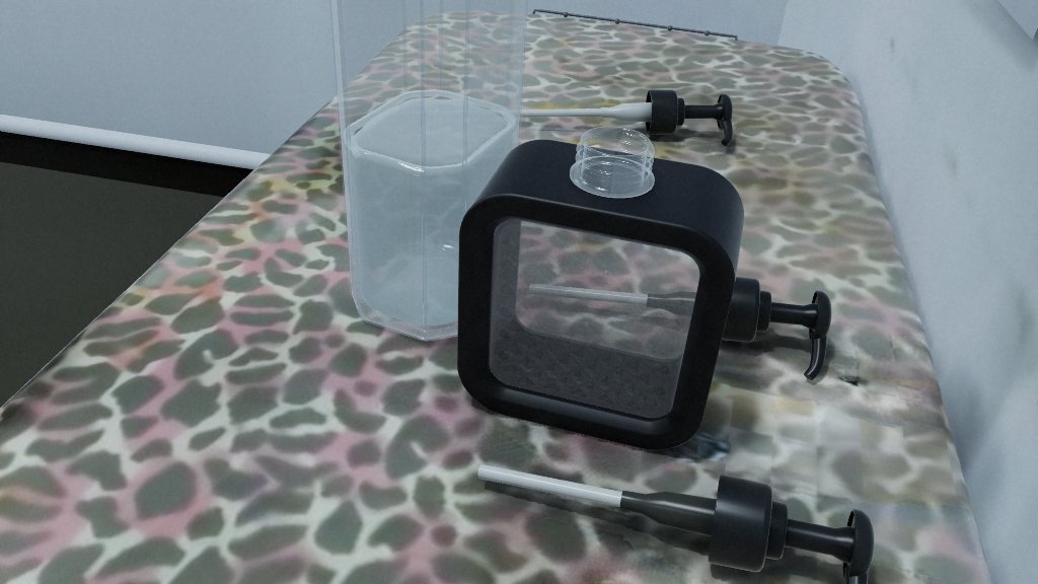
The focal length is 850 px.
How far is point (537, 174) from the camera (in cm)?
31.3
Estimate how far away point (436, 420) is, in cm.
35.7
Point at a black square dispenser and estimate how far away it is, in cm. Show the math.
Position in the image: (602, 343)
Edge pixels: (556, 427), (628, 128)
Span in the image = sqrt((628 - 556)^2 + (427 - 128)^2) = 308 px
Real span ≈ 12.4 cm
Distance from the camera = focal length * real span / span in the image = 850 * 12.4 / 308 = 34.2 cm
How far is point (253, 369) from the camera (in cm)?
37.7
